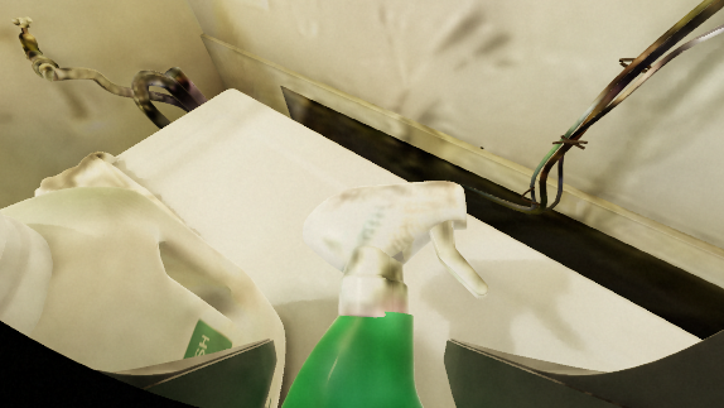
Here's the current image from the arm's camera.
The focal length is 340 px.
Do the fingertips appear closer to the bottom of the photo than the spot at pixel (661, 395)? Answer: No.
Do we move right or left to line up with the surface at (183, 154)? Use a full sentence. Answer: Relative to my fingers, the surface at (183, 154) is on my left.
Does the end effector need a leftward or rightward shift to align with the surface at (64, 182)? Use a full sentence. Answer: Horizontally, the surface at (64, 182) is offset from the gripper to the left.
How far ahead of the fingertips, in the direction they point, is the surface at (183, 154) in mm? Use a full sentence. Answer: The remaining forward travel before the fingers are even with the surface at (183, 154) is 300 mm.
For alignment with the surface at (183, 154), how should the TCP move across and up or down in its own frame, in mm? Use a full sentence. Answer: The in-plane displacement from the gripper axis to the surface at (183, 154) amounts to 209 mm to the left and 20 mm down.
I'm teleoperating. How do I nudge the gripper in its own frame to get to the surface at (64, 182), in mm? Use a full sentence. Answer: The fingertips will meet the surface at (64, 182) after a gripper-frame move of 307 mm to the left, 30 mm down and 240 mm forward.
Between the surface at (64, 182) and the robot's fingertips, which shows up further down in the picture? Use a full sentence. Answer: The robot's fingertips are further down in the picture.
